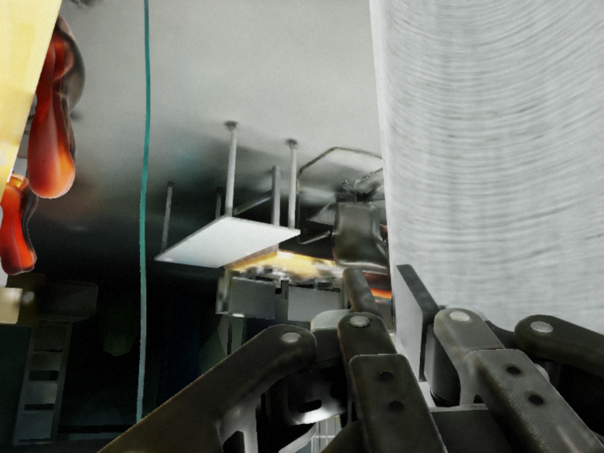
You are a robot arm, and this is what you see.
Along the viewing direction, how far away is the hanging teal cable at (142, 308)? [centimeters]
Around 59.3cm.
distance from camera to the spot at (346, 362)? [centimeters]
Around 11.2cm.
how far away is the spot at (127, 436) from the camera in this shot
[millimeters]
Around 89mm.
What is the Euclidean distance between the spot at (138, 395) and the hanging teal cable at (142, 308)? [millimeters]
Around 96mm.
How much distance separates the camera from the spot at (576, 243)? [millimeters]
Around 201mm.
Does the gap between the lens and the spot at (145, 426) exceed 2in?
Yes.
